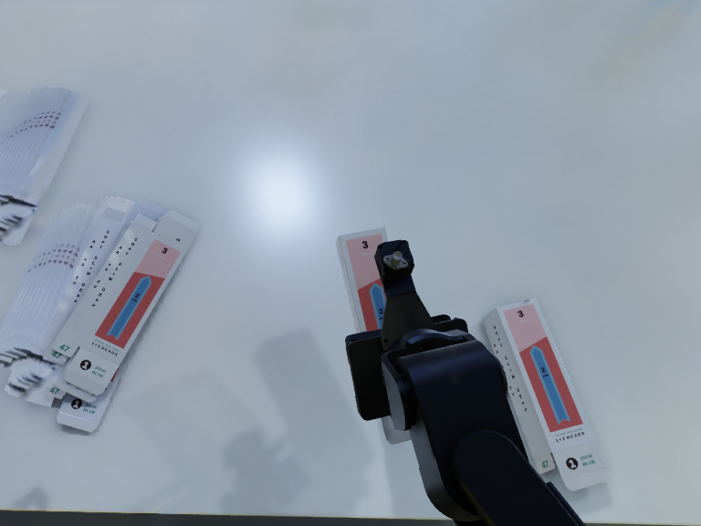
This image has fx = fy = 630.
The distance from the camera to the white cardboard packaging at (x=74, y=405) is 695 mm.
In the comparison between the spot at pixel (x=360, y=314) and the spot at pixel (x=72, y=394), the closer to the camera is the spot at pixel (x=360, y=314).
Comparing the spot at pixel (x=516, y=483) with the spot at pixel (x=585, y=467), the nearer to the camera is the spot at pixel (x=516, y=483).
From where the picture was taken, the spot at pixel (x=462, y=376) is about 410 mm away.
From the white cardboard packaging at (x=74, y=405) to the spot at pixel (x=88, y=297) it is 123 mm.
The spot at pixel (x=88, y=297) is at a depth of 729 mm.
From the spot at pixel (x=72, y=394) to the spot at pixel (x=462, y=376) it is 476 mm.
